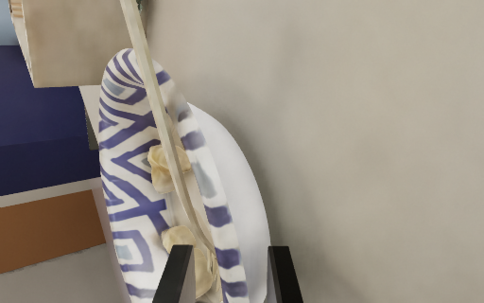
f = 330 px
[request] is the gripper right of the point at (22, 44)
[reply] yes
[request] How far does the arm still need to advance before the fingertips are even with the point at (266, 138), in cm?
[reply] 2.1 centimeters
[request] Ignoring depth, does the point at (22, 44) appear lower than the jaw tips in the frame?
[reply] no
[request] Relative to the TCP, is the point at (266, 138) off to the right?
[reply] yes
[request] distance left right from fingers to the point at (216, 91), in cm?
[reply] left 0.8 centimeters
